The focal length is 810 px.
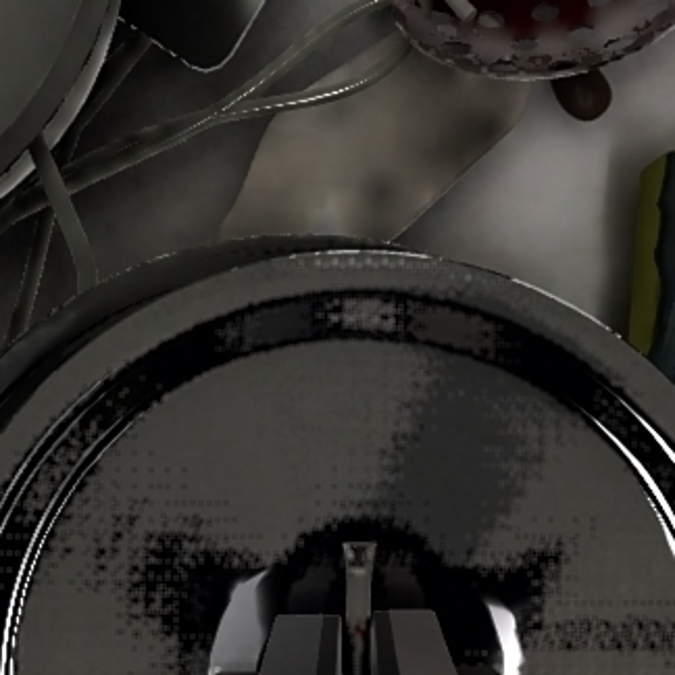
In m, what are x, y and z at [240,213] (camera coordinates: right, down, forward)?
(-0.015, -0.019, 0.128)

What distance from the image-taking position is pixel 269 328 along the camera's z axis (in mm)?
93

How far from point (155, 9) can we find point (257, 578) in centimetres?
8.9

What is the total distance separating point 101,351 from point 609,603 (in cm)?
6.5

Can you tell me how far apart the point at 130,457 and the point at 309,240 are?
3.3 cm

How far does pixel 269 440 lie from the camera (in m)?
0.093

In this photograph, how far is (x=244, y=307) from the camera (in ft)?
0.303

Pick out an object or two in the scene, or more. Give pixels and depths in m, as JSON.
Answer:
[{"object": "slotted utensil", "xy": [209, 5], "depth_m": 0.128}, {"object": "small slotted spoon", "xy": [619, 21], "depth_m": 0.121}]

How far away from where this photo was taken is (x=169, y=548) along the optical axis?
0.304 feet

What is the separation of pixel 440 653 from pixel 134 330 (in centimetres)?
4.8

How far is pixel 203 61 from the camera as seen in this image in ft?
0.420

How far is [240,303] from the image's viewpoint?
0.303 ft

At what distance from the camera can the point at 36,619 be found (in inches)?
3.69

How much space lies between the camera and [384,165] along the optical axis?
129 mm

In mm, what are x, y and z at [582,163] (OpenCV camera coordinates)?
(40, -28, 133)
